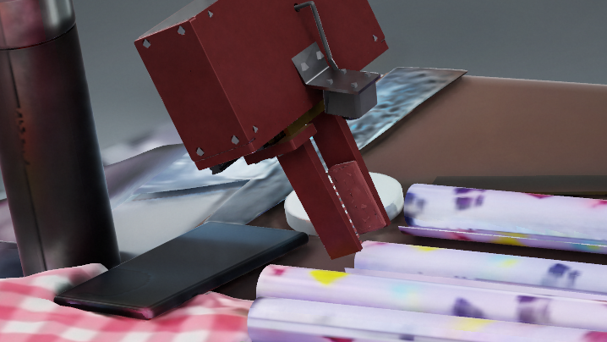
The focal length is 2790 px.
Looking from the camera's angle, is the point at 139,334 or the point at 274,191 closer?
the point at 139,334

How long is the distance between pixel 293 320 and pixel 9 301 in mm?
202

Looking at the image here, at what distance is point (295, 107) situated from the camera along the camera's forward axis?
62.68 inches

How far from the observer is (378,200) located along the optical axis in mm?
1649

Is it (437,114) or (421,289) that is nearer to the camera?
(421,289)

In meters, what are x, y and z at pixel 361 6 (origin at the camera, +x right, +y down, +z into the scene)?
(0.035, -0.098, 1.666)

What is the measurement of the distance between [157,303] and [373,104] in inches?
7.58

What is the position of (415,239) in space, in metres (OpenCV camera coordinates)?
(0.072, 0.044, 1.790)

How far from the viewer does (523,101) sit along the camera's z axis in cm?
198.2

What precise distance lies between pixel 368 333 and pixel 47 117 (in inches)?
11.61

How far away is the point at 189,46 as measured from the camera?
5.072ft

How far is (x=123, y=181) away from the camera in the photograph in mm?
2105

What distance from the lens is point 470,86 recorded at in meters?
2.024

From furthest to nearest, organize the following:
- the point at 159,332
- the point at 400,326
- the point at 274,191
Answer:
1. the point at 274,191
2. the point at 159,332
3. the point at 400,326

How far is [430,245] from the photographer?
1778 mm

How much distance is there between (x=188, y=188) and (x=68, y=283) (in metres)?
0.196

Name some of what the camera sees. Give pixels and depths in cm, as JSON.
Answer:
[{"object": "black thermos", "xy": [77, 230], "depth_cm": 178.3}, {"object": "red checked cloth", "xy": [6, 339], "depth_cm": 165.5}]

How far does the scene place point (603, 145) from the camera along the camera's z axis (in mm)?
1886
